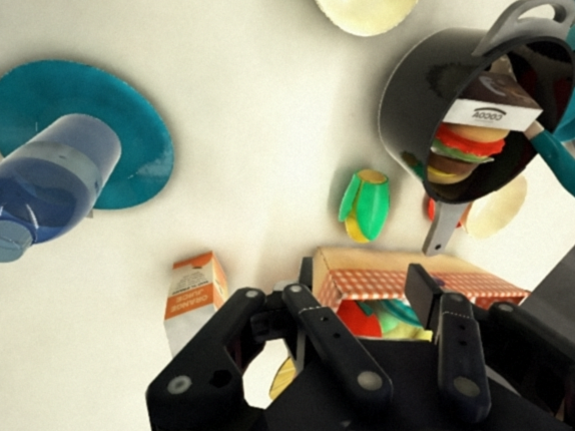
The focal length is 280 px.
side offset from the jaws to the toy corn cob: 2.5 cm to the right.
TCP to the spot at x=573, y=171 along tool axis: 5.5 cm.
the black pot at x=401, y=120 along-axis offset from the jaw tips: 6.2 cm.
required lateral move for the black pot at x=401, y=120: Right.
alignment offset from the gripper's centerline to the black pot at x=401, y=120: 3.5 cm to the right; 9.1 cm up.
